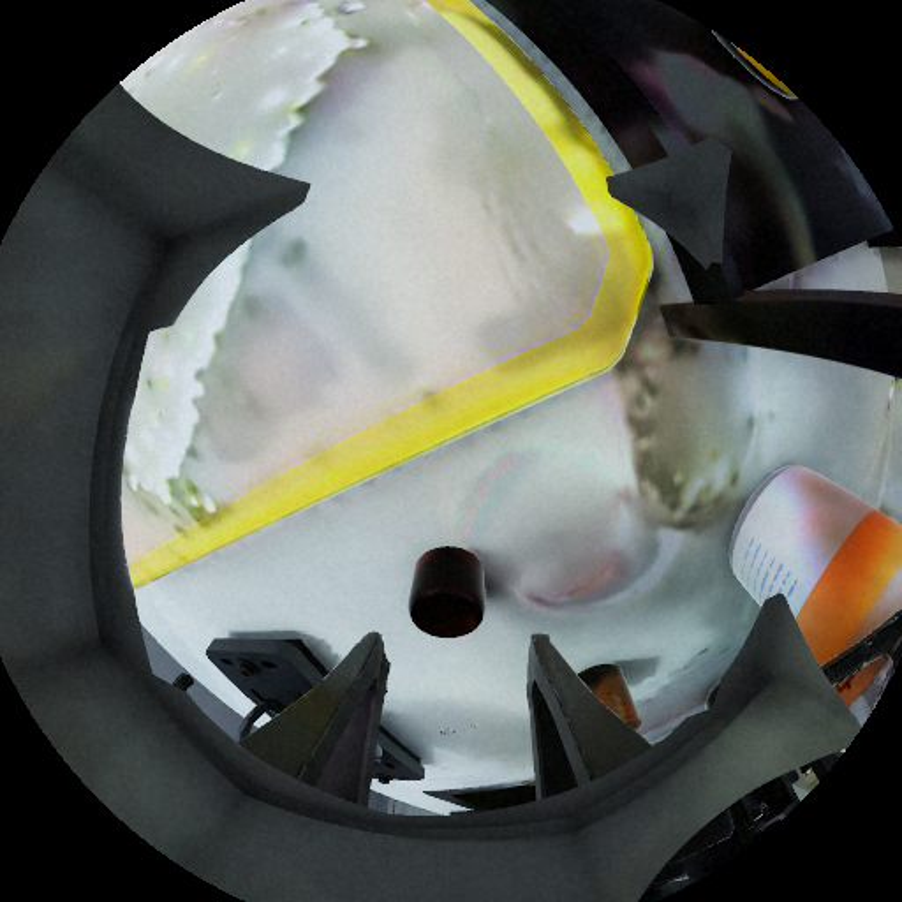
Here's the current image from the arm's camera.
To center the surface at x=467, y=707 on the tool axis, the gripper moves 7 mm to the right and 117 mm down.
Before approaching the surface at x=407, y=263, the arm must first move 13 mm to the left and 106 mm up.
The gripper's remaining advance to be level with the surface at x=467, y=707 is 38 mm.
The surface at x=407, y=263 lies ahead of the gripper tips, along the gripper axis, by 20 mm.
